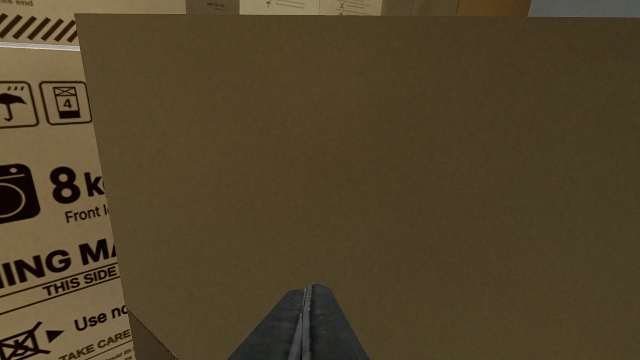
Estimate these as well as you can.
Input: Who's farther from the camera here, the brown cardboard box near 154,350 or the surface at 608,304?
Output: Out of the brown cardboard box near 154,350 and the surface at 608,304, the one further from the camera is the brown cardboard box near 154,350.
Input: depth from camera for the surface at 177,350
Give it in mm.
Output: The estimated depth of the surface at 177,350 from the camera is 233mm.
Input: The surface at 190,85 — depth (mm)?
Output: The camera sees the surface at 190,85 at a depth of 146mm.
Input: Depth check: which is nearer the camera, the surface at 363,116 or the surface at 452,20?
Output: For the surface at 363,116 versus the surface at 452,20, closer to the camera is the surface at 452,20.
